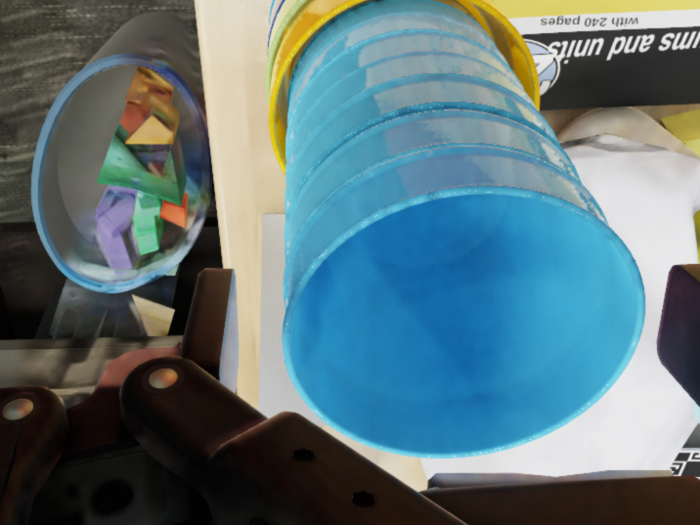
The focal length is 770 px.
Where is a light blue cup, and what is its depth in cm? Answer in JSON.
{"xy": [492, 292], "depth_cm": 20.8}
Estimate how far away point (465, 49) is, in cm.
20.4
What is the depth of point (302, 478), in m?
0.081
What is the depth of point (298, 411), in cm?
64.8
